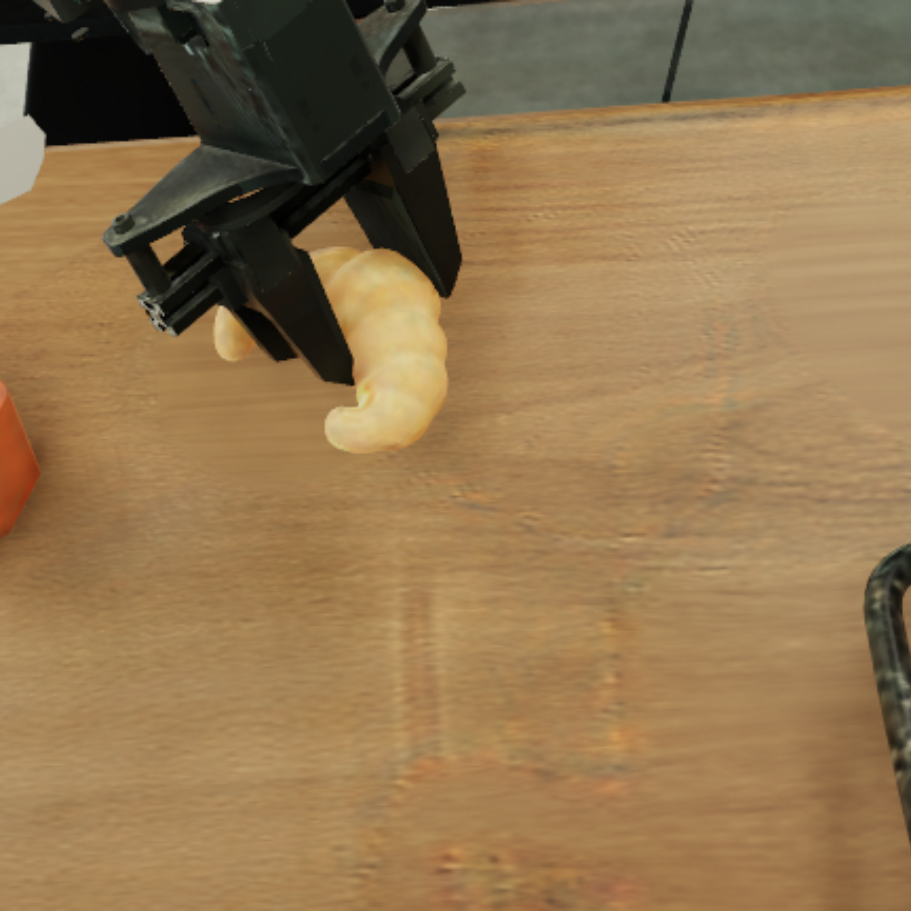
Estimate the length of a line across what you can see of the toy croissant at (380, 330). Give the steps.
Actual size ≈ 5.3 cm
Edge pixels: (374, 248), (391, 451)
Apparent size = sqrt((391 - 374)^2 + (451 - 248)^2) = 204 px
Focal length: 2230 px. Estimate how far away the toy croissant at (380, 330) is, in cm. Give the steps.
Depth = focal length * actual size / apparent size = 2230 * 5.3 / 204 = 57.9 cm
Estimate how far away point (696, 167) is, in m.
0.66
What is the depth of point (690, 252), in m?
0.64
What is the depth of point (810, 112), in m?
0.67
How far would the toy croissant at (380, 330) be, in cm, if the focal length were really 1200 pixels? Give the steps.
Depth = focal length * actual size / apparent size = 1200 * 5.3 / 204 = 31.2 cm
